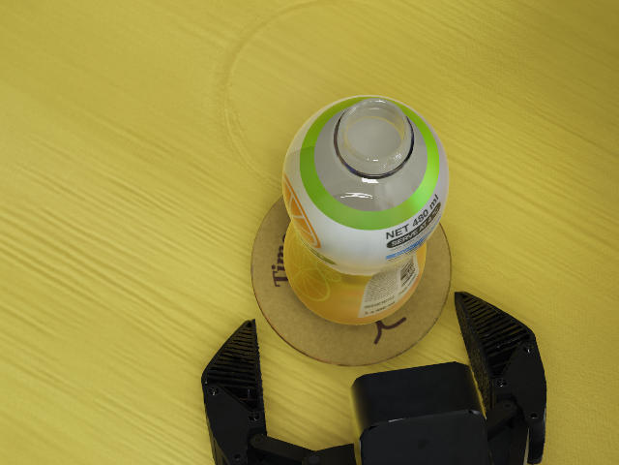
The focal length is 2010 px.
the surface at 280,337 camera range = 37.1 in
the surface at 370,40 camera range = 38.7 in
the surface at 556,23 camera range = 38.9 in
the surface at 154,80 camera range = 38.4 in
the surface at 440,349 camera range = 37.1 in
